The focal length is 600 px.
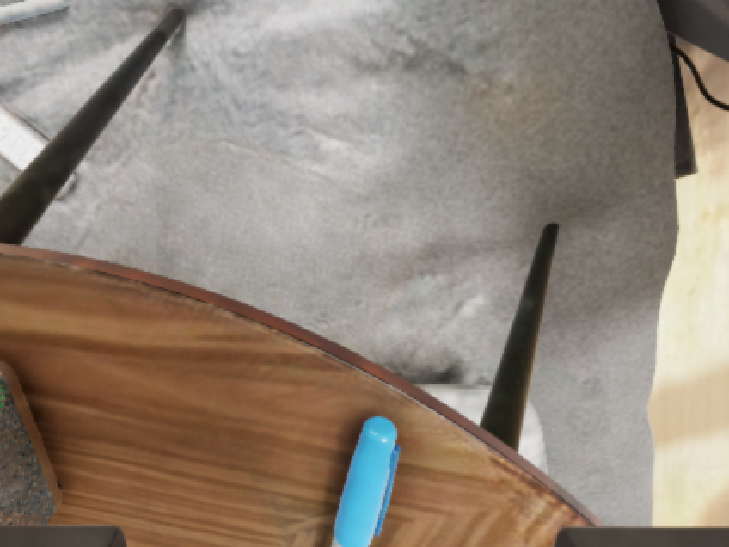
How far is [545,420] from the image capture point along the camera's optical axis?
813 millimetres

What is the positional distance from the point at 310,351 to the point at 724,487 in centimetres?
159.5

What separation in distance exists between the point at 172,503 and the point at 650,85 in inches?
23.98

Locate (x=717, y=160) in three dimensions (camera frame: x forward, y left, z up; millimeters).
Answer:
(1085, -597, 192)

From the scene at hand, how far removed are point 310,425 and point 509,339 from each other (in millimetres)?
342

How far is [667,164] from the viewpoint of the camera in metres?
0.68

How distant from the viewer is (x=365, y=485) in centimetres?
17.8

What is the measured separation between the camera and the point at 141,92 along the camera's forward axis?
2.038 feet

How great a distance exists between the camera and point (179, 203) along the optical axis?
673mm

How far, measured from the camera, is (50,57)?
0.61 m

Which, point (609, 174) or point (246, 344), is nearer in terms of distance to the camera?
point (246, 344)

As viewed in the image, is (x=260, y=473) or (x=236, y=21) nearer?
(x=260, y=473)

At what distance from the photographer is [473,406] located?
24.72 inches

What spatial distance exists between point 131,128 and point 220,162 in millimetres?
107

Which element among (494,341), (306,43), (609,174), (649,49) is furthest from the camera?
(494,341)

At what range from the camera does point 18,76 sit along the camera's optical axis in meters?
0.63

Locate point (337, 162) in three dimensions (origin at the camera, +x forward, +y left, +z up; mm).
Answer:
(627, 29, 117)
